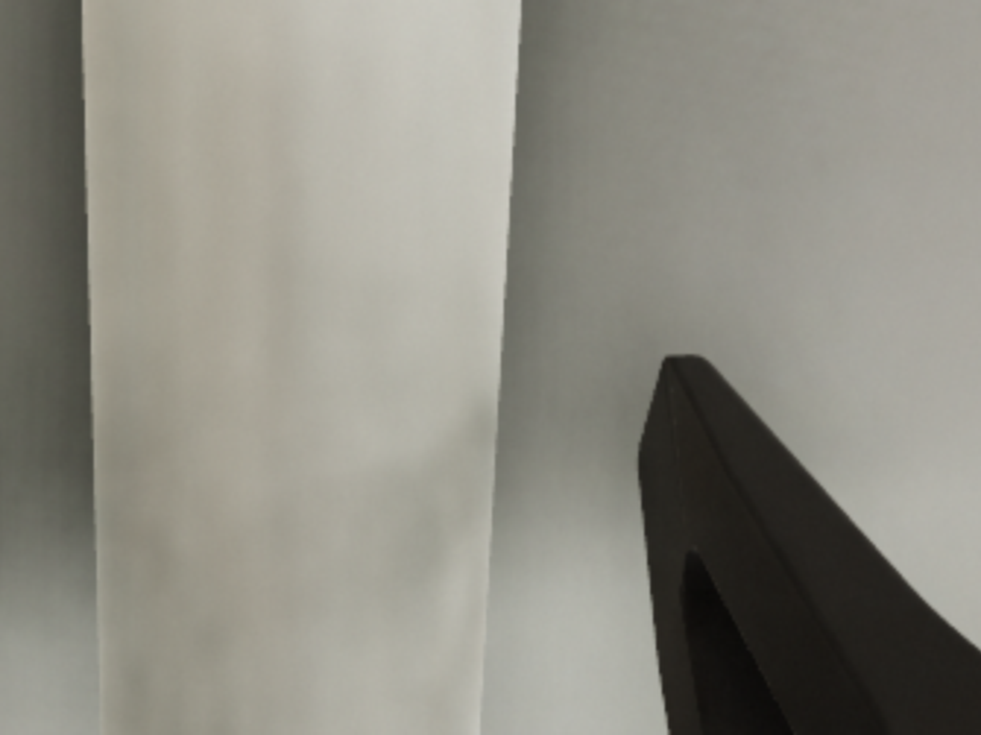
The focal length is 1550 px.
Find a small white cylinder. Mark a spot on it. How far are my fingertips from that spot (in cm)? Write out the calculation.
Where the fingertips would meet: pixel (304, 400), depth ~ 12.7 cm
Small white cylinder: pixel (320, 510), depth ~ 11.6 cm
Ahead = object depth - fingertip depth = 11.6 - 12.7 = -1.1 cm
Right of the fingertips ~ 0.1 cm
Down from the fingertips ~ 0.7 cm
Straight-line distance = sqrt(ahead**2 + right**2 + down**2) = sqrt((-1.1)**2 + 0.1**2 + 0.7**2) = 1.3 cm
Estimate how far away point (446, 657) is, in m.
0.125
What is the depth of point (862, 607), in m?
0.092
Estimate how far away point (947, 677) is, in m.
0.086
